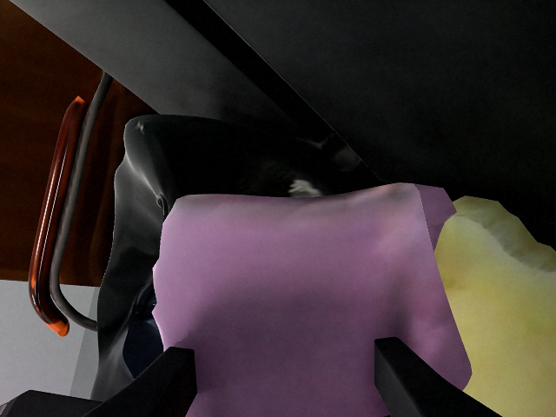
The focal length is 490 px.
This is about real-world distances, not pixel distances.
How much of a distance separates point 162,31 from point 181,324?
0.404m

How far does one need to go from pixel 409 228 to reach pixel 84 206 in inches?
38.47

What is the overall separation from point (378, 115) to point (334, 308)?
10.60 inches

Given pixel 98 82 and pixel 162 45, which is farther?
pixel 98 82

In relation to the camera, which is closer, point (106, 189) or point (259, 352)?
point (259, 352)

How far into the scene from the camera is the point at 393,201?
0.100 m

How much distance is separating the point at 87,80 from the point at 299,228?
3.097ft

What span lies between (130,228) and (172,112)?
206 millimetres

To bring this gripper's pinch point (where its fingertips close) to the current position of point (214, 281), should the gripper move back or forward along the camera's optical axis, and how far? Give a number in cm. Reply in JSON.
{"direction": "back", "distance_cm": 2.1}

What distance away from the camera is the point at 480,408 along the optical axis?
6.8 centimetres

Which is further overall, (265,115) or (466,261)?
(265,115)

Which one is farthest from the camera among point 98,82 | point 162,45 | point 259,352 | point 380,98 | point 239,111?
point 98,82

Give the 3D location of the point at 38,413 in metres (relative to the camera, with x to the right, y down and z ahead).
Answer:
(-0.089, 0.076, 0.183)

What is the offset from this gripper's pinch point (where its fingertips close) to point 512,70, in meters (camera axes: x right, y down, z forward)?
(0.103, -0.092, 0.105)

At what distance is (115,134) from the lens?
98.0 centimetres

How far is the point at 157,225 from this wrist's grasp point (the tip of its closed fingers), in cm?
53.0

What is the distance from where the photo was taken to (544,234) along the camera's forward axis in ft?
1.084

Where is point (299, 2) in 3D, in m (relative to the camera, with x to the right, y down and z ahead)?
(0.012, -0.114, 0.269)

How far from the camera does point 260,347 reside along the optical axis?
9.2 centimetres

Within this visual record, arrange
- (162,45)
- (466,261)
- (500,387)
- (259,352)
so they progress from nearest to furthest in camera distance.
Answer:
(259,352) → (500,387) → (466,261) → (162,45)

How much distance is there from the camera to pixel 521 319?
0.272 m

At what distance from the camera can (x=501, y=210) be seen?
0.312m

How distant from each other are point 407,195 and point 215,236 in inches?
1.60

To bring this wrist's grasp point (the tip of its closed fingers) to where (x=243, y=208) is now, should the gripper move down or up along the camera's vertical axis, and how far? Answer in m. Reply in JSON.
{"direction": "up", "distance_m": 0.031}

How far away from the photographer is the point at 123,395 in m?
0.075

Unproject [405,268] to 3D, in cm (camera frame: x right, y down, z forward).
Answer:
(2.6, 1.2, 9.9)

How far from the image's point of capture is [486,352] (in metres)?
0.280
